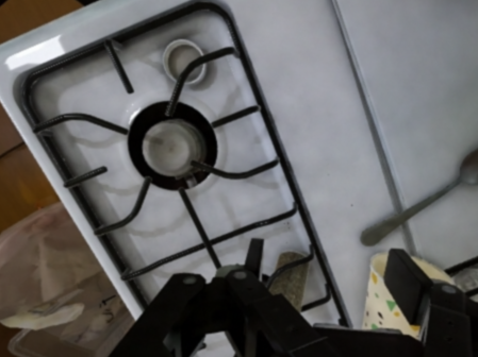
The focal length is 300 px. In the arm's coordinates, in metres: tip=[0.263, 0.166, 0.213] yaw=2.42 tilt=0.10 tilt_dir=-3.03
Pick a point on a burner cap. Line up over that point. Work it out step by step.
Burner cap: pixel (178, 135)
Going straight down, the gripper lands at: (288, 190)
Offset right in the image ≈ -0.128 m
Offset up in the image ≈ 0.056 m
Image right, in the arm's axes = (cos(yaw), sin(yaw)) = (cos(2.42), sin(2.42)) = (-0.751, 0.661)
Image up, in the arm's axes = (-sin(yaw), cos(yaw)) = (-0.661, -0.751)
Move = offset right × image right + offset up × image up = -0.128 × (-0.751, 0.661) + 0.056 × (-0.661, -0.751) = (0.059, -0.127) m
Goal = tip + move = (0.263, 0.166) + (0.059, -0.127) = (0.322, 0.039) m
Distance to move = √(0.059² + (-0.127)²) = 0.140 m
Already lined up (within 0.02 m)? 0.140 ≥ 0.02, so no
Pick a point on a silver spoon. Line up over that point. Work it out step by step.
Silver spoon: pixel (474, 170)
Going straight down, the gripper lands at: (288, 190)
Offset right in the image ≈ 0.207 m
Offset up in the image ≈ 0.041 m
Image right, in the arm's axes = (cos(yaw), sin(yaw)) = (cos(2.42), sin(2.42)) = (-0.751, 0.661)
Image up, in the arm's axes = (-sin(yaw), cos(yaw)) = (-0.661, -0.751)
Move = offset right × image right + offset up × image up = 0.207 × (-0.751, 0.661) + 0.041 × (-0.661, -0.751) = (-0.183, 0.106) m
Goal = tip + move = (0.263, 0.166) + (-0.183, 0.106) = (0.080, 0.272) m
Distance to move = √((-0.183)² + 0.106²) = 0.211 m
Already lined up (within 0.02 m)? 0.211 ≥ 0.02, so no
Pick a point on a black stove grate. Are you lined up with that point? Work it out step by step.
Black stove grate: pixel (48, 69)
Going straight down, the gripper lands at: (288, 190)
Offset right in the image ≈ -0.252 m
Offset up in the image ≈ 0.111 m
Image right, in the arm's axes = (cos(yaw), sin(yaw)) = (cos(2.42), sin(2.42)) = (-0.751, 0.661)
Image up, in the arm's axes = (-sin(yaw), cos(yaw)) = (-0.661, -0.751)
Move = offset right × image right + offset up × image up = -0.252 × (-0.751, 0.661) + 0.111 × (-0.661, -0.751) = (0.116, -0.250) m
Goal = tip + move = (0.263, 0.166) + (0.116, -0.250) = (0.379, -0.084) m
Distance to move = √(0.116² + (-0.250)²) = 0.276 m
Lined up (within 0.02 m)? 0.276 ≥ 0.02, so no
